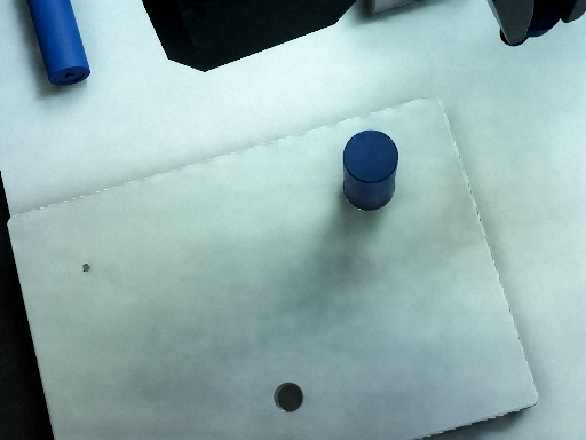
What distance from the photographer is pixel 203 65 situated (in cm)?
17.4

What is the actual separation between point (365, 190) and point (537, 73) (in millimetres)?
88

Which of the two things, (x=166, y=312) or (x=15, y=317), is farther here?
(x=15, y=317)

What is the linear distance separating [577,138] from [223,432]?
15.4 centimetres

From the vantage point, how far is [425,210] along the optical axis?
0.311m

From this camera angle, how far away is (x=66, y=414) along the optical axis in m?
0.305

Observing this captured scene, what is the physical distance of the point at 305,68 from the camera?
338mm

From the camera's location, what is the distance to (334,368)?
30.3 cm

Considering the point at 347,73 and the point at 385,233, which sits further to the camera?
the point at 347,73

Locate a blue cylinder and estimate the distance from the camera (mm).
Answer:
(372,150), 279 mm

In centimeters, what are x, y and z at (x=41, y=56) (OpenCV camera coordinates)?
(-9.0, -5.9, 34.5)

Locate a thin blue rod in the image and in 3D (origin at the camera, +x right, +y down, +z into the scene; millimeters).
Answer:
(66, 39), at (-78, -62, 330)

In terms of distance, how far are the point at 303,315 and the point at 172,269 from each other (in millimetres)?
45

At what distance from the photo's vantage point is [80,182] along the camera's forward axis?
334 mm

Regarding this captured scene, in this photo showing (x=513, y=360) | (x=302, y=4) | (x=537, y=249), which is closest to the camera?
(x=302, y=4)

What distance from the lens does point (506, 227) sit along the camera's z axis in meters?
0.322

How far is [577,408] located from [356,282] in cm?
8.2

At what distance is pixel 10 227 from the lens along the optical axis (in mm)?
319

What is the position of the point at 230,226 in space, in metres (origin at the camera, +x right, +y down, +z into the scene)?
(-0.020, 0.002, 0.314)
